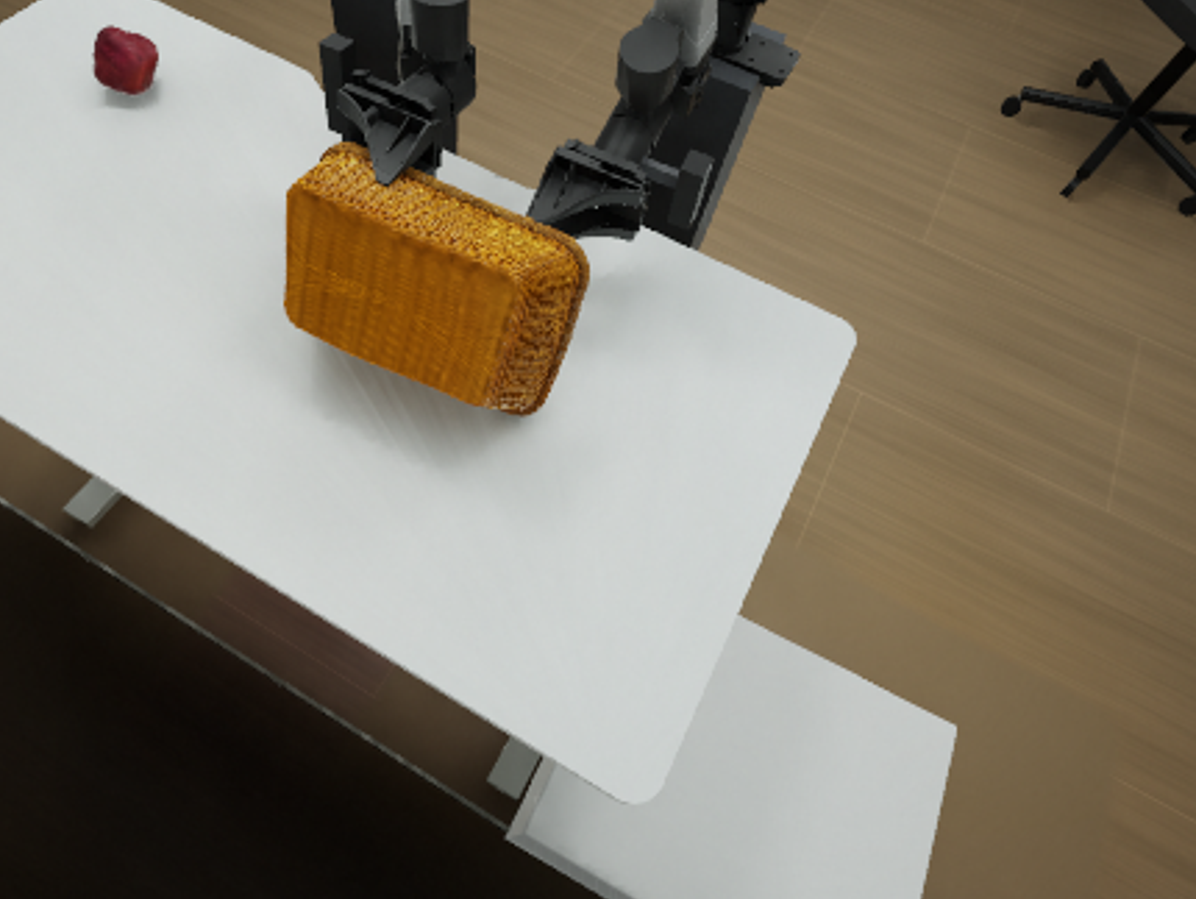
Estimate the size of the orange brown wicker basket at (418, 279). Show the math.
Real span ≈ 27.8 cm
Edge pixels: (287, 220), (569, 341)
Apparent span = √((569 − 287)² + (341 − 220)²) = 307 px
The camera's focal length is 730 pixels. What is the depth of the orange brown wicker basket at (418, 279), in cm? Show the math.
Distance = focal length × real span ÷ apparent span = 730 × 27.8 ÷ 307 = 66.1 cm
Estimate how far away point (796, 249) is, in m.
2.010
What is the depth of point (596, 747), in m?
0.626
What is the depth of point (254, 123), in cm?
95.2
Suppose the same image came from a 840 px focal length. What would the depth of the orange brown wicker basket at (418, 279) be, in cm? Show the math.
Distance = focal length × real span ÷ apparent span = 840 × 27.8 ÷ 307 = 76.1 cm
